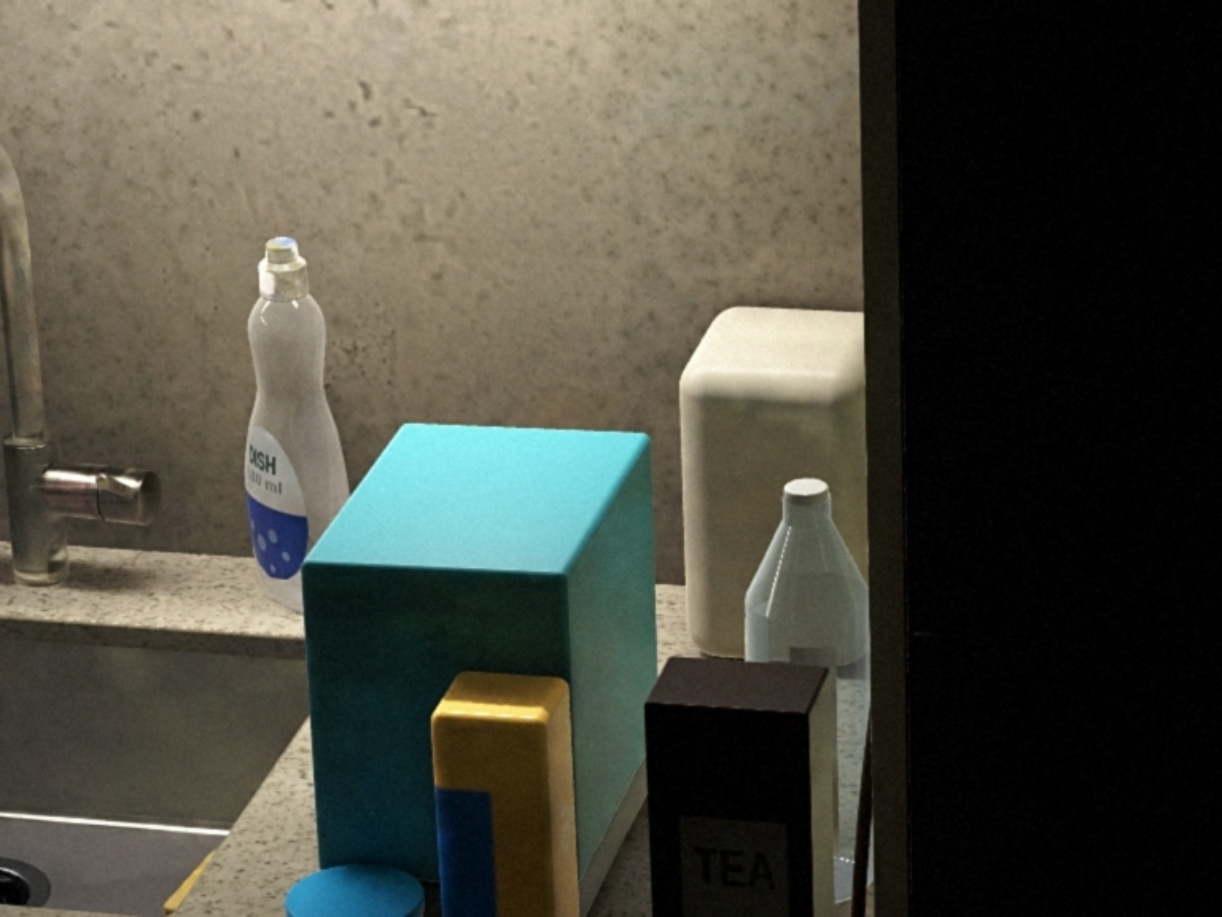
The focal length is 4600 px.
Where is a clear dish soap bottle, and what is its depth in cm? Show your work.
Pixel: (290, 368)
Opposite edges: (248, 428), (333, 419)
Size in pixels = sqrt((333 - 248)^2 + (428 - 419)^2) = 85 px
Real size: about 6.1 cm
Depth = focal length * real size / size in pixels = 4600 * 6.1 / 85 = 330.1 cm
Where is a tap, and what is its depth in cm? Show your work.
Pixel: (27, 478)
Opposite edges: (54, 431), (67, 577)
Size in pixels = sqrt((67 - 54)^2 + (577 - 431)^2) = 147 px
Real size: about 10.8 cm
Depth = focal length * real size / size in pixels = 4600 * 10.8 / 147 = 338.0 cm
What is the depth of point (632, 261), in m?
3.107
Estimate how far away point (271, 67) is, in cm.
311.4
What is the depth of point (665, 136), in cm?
306.6
